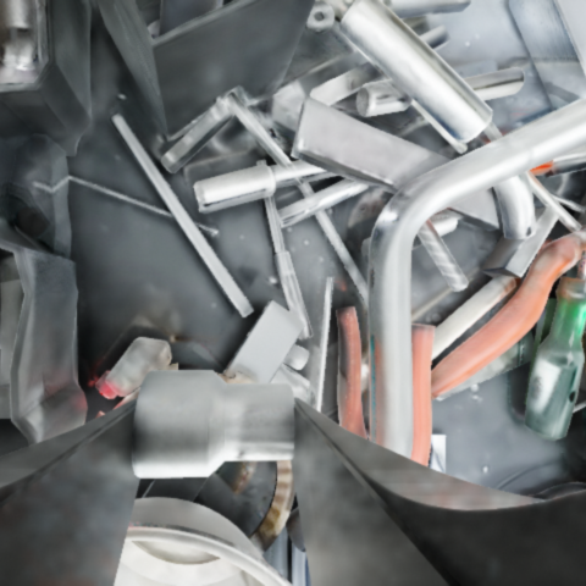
Q: Let's figure out how wide the large socket is. A rough figure will do.
A: 3 centimetres
Q: What would the large socket measure tip to tip? A rough figure will do.
A: 4 centimetres
